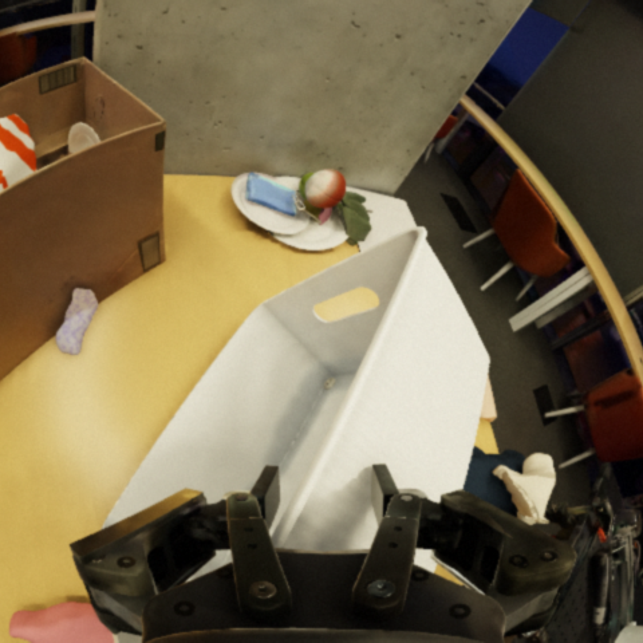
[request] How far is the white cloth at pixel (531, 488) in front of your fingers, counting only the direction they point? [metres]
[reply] It's 0.229 metres.
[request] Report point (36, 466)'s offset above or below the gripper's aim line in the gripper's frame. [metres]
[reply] Shift 0.106 metres down.
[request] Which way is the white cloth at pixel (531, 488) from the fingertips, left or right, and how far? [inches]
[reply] 12.2 inches right, roughly.
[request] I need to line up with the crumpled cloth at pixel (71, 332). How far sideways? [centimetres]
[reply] Maybe 37.0 centimetres left.
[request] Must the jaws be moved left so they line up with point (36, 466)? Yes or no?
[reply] Yes.
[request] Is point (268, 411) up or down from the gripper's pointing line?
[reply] Go down.
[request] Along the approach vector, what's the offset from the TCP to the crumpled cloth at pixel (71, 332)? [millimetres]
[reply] The crumpled cloth at pixel (71, 332): 199 millimetres.
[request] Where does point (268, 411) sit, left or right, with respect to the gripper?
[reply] It's left for point (268, 411).
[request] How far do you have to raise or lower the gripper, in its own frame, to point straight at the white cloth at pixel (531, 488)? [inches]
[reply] Go 6.1 inches down.
